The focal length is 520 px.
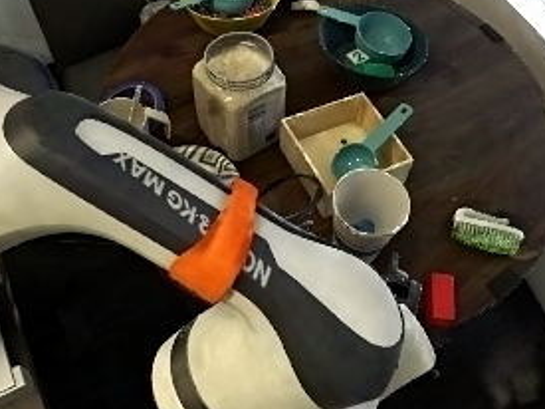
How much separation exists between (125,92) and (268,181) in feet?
0.891

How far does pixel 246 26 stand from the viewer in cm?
83.2

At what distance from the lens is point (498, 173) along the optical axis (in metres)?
0.743

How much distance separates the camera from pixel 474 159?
2.474ft

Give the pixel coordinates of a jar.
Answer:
(254, 94)

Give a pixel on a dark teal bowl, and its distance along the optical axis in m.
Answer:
(331, 38), 0.837 m

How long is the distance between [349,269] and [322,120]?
47.9 centimetres

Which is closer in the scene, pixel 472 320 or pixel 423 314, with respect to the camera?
pixel 423 314

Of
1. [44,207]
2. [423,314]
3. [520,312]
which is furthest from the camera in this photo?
[520,312]

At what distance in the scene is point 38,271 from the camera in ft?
5.906

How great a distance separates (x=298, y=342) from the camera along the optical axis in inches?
9.97

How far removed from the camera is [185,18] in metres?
0.895

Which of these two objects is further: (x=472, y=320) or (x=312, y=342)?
(x=472, y=320)

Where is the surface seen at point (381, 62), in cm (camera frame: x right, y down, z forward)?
(17.2, -22.9, 80.8)

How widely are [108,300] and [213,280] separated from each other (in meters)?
1.627

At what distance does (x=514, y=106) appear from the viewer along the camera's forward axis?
0.817 meters

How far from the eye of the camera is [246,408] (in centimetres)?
28.6

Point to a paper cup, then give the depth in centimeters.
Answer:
(365, 193), 62.7 centimeters

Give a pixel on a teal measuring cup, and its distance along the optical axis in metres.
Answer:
(379,34), 0.853 metres

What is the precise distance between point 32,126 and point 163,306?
62.40 inches

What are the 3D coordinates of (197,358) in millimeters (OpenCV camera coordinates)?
(-46, 92, 303)
